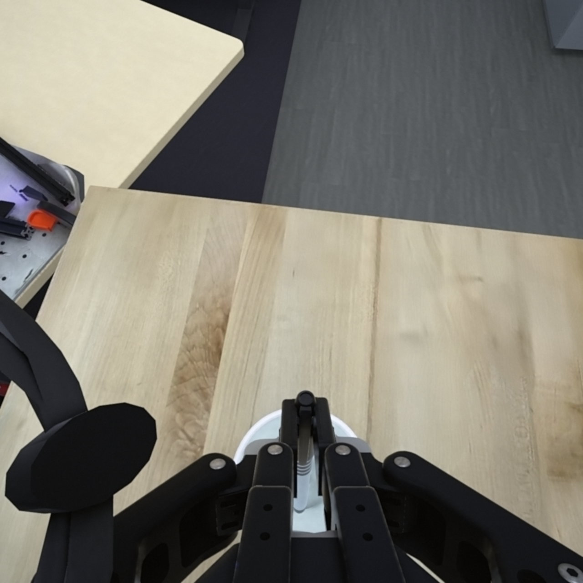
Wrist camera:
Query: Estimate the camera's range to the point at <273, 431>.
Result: roughly 29.2 cm
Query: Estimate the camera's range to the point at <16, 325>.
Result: roughly 6.3 cm
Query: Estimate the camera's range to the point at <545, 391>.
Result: roughly 36.8 cm
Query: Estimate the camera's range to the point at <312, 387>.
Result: roughly 37.2 cm
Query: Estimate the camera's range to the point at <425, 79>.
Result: roughly 174.5 cm
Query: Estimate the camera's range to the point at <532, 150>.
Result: roughly 159.0 cm
